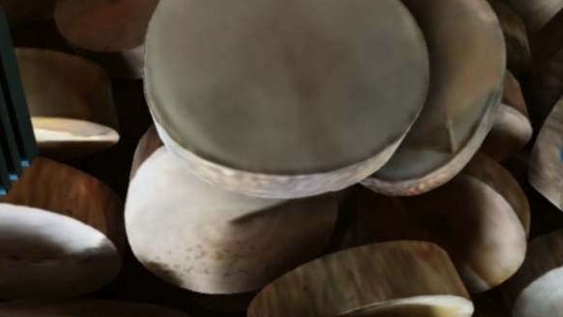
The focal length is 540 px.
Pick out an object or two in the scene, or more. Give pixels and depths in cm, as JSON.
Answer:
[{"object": "grey wooden disc", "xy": [275, 116], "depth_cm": 13.5}]

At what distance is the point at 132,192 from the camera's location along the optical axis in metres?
0.16

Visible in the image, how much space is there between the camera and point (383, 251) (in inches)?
6.19

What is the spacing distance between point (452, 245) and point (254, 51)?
0.11m

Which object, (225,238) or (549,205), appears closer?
(225,238)

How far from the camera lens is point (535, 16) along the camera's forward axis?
218 millimetres

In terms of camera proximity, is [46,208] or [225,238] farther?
[225,238]

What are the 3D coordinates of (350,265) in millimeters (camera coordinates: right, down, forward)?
(20, 31, 154)

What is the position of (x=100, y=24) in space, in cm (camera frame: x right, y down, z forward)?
(-5.6, -4.1, 16.6)

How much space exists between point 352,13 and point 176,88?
0.05 m

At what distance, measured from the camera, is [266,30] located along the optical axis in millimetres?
147

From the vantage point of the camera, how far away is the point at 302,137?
13.2 cm

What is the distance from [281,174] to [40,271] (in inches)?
4.11

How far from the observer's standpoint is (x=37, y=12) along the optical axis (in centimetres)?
22.1

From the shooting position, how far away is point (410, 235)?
20.5 centimetres

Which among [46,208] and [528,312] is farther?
[528,312]

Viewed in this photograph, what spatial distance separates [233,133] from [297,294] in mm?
54

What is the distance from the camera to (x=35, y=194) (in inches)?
6.08
